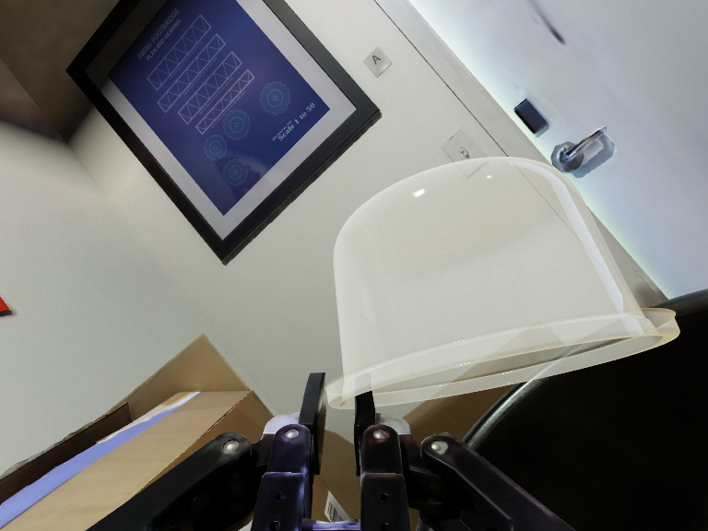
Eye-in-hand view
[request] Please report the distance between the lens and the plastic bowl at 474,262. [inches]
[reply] 5.5 in
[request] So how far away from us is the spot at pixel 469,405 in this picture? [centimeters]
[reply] 106.2 cm
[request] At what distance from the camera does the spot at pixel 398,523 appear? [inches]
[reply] 4.1 in
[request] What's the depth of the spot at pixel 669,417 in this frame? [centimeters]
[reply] 28.6 cm
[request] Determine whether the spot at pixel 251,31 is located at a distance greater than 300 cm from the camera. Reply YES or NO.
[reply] NO
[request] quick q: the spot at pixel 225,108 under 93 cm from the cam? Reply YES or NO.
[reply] NO
